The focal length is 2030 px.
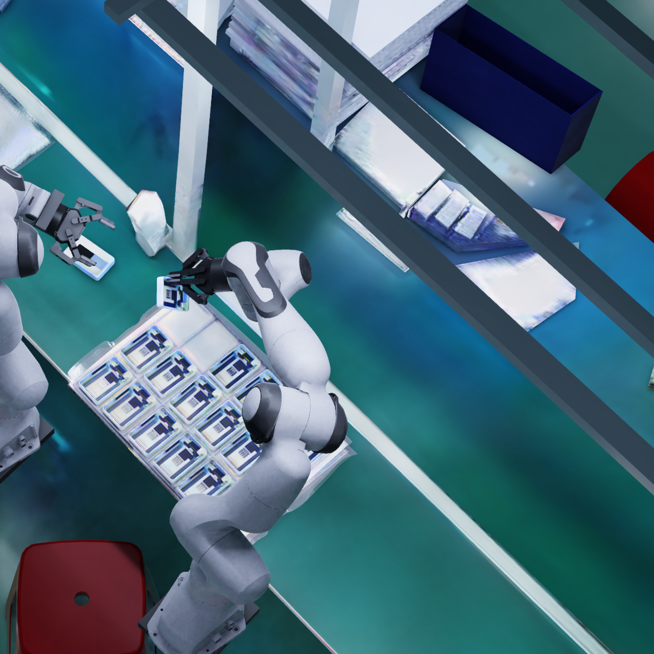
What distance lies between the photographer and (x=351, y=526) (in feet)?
14.877

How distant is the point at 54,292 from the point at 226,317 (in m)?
0.404

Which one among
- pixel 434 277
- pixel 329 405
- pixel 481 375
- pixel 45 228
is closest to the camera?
pixel 434 277

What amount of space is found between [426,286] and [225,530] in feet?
3.388

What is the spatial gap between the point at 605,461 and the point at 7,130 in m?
1.637

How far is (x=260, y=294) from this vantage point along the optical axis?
13.521 feet

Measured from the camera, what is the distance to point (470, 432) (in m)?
4.685

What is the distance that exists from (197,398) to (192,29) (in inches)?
45.00

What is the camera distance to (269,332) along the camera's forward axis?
4.078 meters

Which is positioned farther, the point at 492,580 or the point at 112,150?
the point at 112,150

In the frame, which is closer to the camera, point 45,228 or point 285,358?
point 285,358

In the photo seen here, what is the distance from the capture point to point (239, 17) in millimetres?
4940

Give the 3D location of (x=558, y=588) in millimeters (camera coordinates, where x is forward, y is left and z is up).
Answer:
(4531, -516, -584)

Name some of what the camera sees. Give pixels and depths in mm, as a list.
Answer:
- dark blue bin [482, 56]: 5017 mm
- metal upright post [189, 149]: 4369 mm

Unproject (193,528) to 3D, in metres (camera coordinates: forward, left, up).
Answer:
(4.063, 0.267, -0.403)

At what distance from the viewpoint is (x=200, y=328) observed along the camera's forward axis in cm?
469.3

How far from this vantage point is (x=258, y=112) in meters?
3.642

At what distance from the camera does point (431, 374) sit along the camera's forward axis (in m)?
4.743
